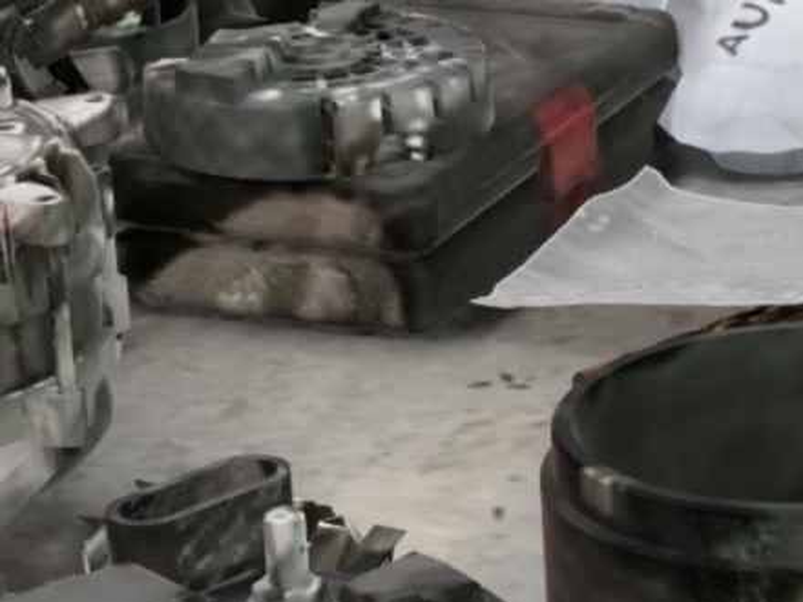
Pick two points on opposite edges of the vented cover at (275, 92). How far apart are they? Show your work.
Physical span ≈ 10.9 cm
Endpoints: (142, 100), (488, 81)
Span in pixels = √((488 − 142)² + (100 − 81)²) = 347 px
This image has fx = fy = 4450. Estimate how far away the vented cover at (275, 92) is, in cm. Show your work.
Distance = focal length × physical span / span in pixels = 4450 × 10.9 / 347 = 139.8 cm
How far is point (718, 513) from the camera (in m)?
0.941
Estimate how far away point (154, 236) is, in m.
1.415
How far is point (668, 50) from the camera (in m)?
1.539
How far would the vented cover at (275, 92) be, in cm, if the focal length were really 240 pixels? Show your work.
Distance = focal length × physical span / span in pixels = 240 × 10.9 / 347 = 7.5 cm
